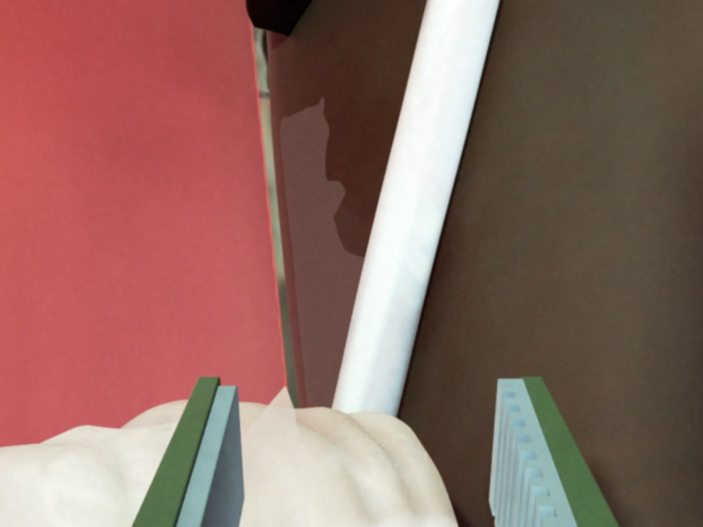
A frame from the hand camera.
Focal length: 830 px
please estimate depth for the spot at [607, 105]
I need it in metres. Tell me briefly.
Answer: Looks like 0.509 m.
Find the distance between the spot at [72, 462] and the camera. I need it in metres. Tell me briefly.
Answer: Looks like 0.338 m.
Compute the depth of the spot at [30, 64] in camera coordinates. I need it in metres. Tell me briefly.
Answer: 0.775 m from the camera.
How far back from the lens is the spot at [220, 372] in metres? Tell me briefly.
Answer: Somewhere near 0.769 m.
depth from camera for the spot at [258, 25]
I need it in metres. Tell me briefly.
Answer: Estimated at 0.811 m.
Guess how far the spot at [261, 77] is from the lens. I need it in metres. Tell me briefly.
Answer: Roughly 0.922 m.
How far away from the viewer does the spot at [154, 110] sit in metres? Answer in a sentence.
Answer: It's 0.830 m away.
